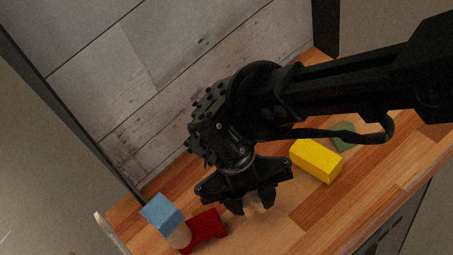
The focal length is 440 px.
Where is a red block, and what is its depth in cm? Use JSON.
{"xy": [214, 227], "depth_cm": 51.2}
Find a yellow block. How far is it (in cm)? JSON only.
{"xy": [328, 168], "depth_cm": 51.3}
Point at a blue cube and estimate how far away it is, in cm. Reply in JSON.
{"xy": [168, 220], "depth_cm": 43.2}
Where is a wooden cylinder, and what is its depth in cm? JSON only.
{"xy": [180, 243], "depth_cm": 49.5}
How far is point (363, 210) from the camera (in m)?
0.512
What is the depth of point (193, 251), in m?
0.538
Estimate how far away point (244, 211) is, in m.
0.483
